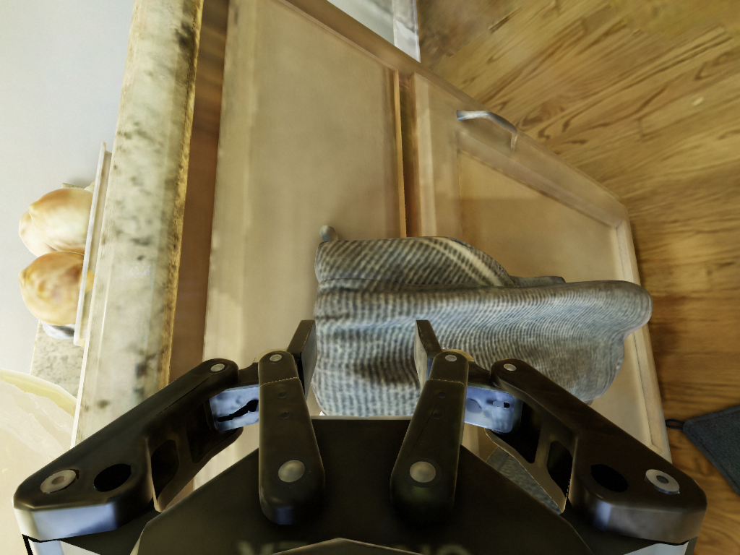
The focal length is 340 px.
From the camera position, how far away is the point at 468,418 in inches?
4.55

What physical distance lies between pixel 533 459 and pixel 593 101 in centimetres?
103.2

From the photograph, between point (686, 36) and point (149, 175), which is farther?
point (686, 36)

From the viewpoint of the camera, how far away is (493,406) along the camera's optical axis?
0.112 meters

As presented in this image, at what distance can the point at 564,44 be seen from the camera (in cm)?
91.9

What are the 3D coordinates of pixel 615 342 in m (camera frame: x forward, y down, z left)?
(0.334, 0.065, -0.245)

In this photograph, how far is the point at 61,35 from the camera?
69.8 centimetres

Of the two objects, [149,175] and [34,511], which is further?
[149,175]

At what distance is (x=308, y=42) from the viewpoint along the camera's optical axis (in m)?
0.248

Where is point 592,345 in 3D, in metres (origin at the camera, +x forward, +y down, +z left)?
(0.314, 0.064, -0.209)

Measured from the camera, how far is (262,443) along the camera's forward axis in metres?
0.073

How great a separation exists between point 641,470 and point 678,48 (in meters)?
1.034

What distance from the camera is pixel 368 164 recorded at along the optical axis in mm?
263

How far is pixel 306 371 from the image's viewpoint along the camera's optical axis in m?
0.133

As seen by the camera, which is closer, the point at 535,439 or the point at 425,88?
the point at 535,439

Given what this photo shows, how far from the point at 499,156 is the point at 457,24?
1.191 meters

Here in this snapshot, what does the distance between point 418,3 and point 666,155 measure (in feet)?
4.108
